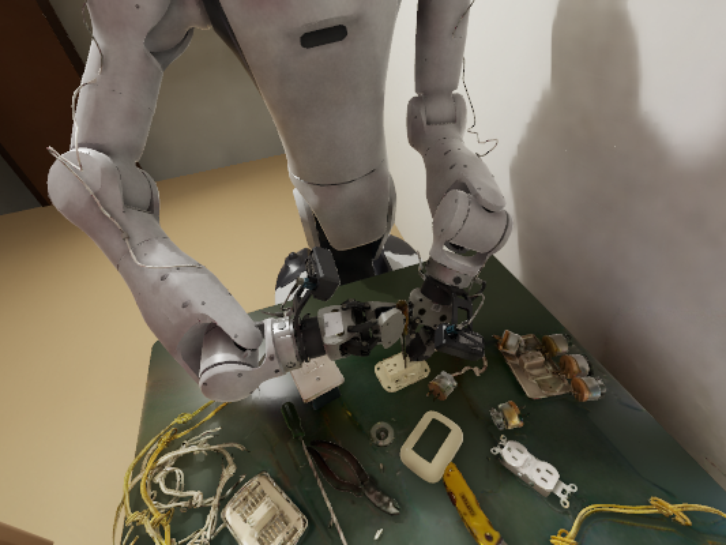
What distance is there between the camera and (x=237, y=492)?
0.51 m

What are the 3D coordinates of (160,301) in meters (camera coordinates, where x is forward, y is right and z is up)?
(0.461, -0.268, -0.039)

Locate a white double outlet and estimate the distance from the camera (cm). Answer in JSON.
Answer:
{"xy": [510, 455], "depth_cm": 49.3}

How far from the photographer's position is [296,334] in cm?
49.0

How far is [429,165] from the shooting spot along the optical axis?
64.4cm

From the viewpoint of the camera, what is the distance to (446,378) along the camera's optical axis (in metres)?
0.58

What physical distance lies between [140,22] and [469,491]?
2.542 feet

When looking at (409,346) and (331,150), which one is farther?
(331,150)

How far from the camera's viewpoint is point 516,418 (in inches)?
20.58

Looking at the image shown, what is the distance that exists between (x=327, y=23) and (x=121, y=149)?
13.59 inches

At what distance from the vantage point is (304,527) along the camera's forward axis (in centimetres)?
46.9

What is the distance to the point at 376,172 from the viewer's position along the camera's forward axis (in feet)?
2.45

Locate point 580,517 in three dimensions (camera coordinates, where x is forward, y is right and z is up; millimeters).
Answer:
(447, 271, -304)

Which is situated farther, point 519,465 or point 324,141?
point 324,141

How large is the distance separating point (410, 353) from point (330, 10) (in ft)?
1.74

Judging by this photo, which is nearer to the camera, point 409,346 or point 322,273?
point 322,273

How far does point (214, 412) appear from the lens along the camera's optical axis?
612mm

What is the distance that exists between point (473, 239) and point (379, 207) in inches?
12.19
